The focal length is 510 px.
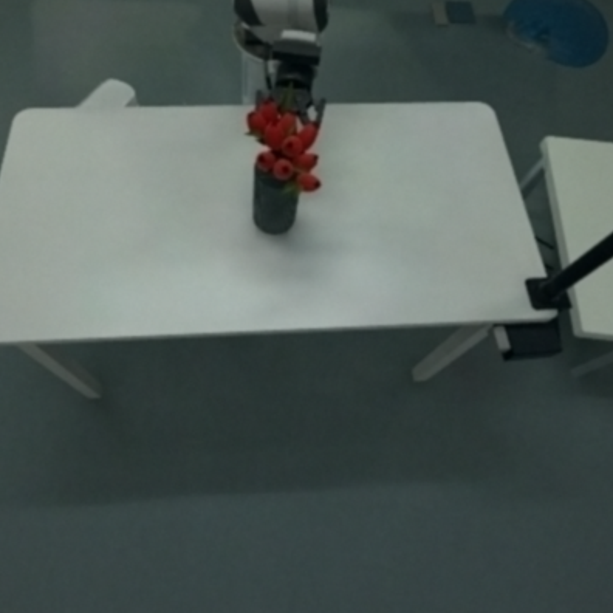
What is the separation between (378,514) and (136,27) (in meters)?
2.296

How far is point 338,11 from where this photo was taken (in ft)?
8.006

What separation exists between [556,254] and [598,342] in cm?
35.6

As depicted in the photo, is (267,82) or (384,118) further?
(267,82)

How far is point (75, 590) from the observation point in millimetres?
1502

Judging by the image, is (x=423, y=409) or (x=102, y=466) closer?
(x=102, y=466)

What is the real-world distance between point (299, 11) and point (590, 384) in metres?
1.609

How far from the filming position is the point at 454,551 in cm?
165.3

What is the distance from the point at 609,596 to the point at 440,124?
143.8 cm

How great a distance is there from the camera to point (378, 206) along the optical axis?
3.821ft

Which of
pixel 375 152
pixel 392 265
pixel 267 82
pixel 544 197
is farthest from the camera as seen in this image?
pixel 544 197

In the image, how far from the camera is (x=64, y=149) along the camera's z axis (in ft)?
3.713

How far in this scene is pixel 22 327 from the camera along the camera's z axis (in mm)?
982

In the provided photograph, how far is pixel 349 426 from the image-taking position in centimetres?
174.2

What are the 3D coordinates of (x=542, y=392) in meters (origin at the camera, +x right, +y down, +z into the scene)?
(0.795, 0.277, 1.855)

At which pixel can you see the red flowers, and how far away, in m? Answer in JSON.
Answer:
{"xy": [293, 161], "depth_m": 0.865}

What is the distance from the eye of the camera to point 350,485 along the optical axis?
1.681m

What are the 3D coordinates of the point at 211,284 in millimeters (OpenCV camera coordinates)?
(-199, -51, 1056)
